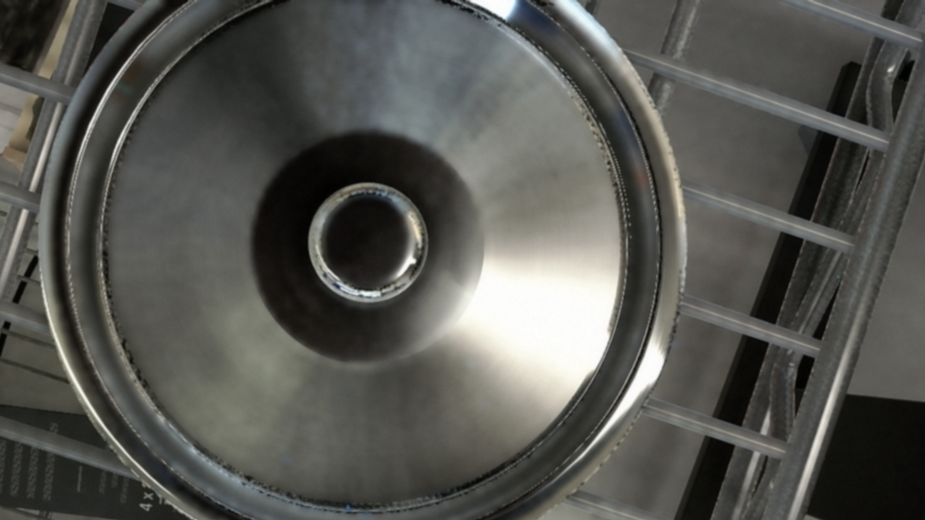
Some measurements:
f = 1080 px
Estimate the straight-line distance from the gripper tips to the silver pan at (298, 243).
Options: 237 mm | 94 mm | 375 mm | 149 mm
94 mm
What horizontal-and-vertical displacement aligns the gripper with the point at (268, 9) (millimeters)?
18 mm to the left, then 12 mm up
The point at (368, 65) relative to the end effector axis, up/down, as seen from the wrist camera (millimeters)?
4 mm up
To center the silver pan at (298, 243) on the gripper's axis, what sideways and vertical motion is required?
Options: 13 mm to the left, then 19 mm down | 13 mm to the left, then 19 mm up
13 mm to the left, then 19 mm down
